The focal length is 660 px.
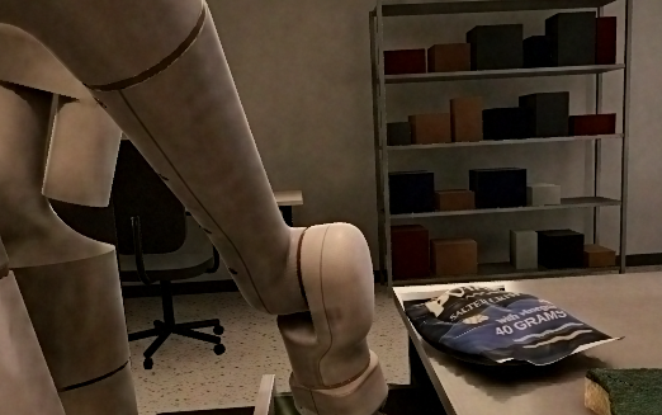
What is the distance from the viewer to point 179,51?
0.379 meters

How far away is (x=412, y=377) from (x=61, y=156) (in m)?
0.592

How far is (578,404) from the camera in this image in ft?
1.659

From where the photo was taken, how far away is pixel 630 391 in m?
0.450

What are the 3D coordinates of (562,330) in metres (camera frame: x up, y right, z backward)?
(-0.112, 0.209, -0.586)

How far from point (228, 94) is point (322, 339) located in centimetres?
25.5

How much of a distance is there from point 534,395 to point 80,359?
0.375 meters

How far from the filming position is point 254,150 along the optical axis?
1.583ft

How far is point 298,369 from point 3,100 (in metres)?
0.341

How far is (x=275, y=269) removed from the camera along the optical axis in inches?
22.31

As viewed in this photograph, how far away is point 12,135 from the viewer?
54.3 centimetres

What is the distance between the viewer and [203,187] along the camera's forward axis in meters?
0.467

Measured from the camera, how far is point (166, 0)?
1.185 ft

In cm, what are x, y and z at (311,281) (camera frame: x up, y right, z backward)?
(-6.5, -1.7, -56.8)

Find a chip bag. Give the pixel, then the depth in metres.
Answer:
[530,324], 0.591 metres
